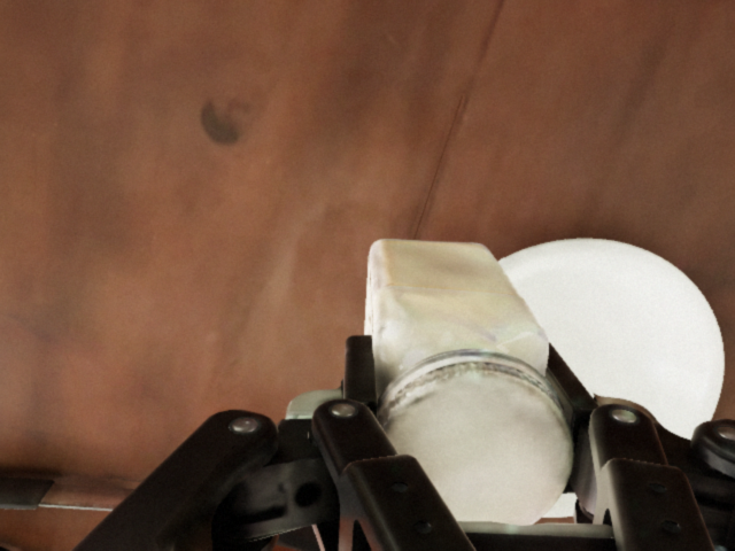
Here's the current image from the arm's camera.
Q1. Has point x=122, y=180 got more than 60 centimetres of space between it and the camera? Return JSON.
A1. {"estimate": false}

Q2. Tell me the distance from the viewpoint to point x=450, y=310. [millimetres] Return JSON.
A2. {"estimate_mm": 157}

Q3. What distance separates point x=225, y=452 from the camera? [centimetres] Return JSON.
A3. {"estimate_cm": 10.9}

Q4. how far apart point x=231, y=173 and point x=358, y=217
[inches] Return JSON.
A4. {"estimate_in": 2.3}

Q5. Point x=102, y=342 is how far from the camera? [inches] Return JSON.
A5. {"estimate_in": 12.0}

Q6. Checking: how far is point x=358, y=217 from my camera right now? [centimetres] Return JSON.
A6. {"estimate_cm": 28.9}

